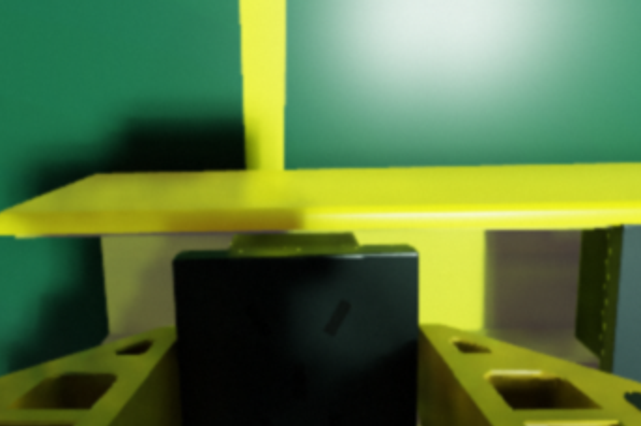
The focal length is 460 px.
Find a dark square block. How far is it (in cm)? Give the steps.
Location: (335, 410)
Opposite edges: (177, 364), (418, 359)
Size in the image = √((418 − 177)² + (364 − 359)²) = 241 px
Real size ≈ 4.3 cm
Depth = focal length × real size ÷ size in the image = 460 × 4.3 ÷ 241 = 8.2 cm
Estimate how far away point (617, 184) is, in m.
0.112
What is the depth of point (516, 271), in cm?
14.6
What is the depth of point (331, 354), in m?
0.082
